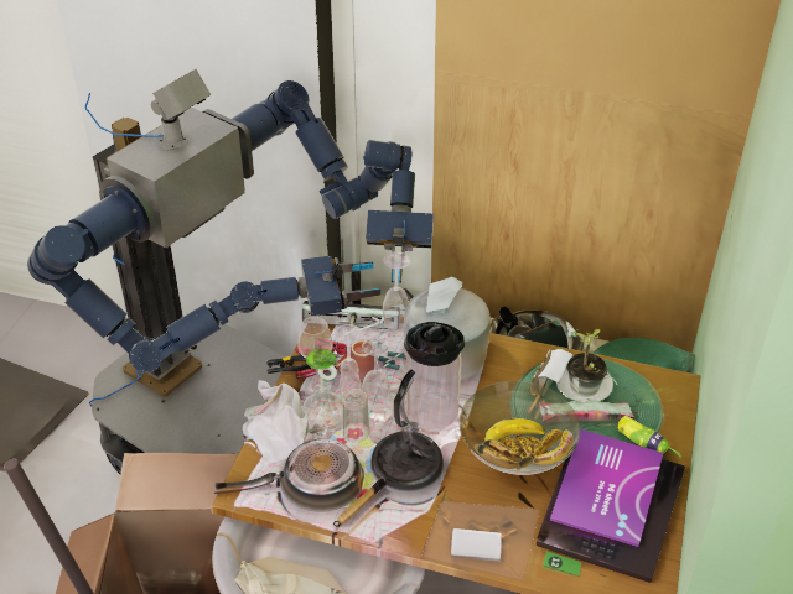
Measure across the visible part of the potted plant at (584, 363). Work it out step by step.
Physical size ≈ 9.7 cm
Edges: (567, 365), (604, 361)
Size in pixels = √((604 − 567)² + (365 − 361)²) = 37 px
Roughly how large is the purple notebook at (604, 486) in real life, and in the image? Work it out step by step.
Physical size ≈ 20.6 cm
Edges: (565, 475), (650, 499)
Size in pixels = √((650 − 565)² + (499 − 475)²) = 88 px
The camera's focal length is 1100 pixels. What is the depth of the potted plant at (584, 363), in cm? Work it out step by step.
Distance from the camera = focal length × physical size ÷ size in pixels = 1100 × 9.7 ÷ 37 = 288.4 cm
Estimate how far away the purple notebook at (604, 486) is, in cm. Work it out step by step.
Distance from the camera = focal length × physical size ÷ size in pixels = 1100 × 20.6 ÷ 88 = 257.5 cm
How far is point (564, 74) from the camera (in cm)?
298.4
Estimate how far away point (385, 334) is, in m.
3.045
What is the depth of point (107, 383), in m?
3.377
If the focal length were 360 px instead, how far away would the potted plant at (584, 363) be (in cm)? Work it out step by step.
Distance from the camera = focal length × physical size ÷ size in pixels = 360 × 9.7 ÷ 37 = 94.4 cm
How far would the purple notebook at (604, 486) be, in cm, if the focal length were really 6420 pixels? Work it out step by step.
Distance from the camera = focal length × physical size ÷ size in pixels = 6420 × 20.6 ÷ 88 = 1502.9 cm
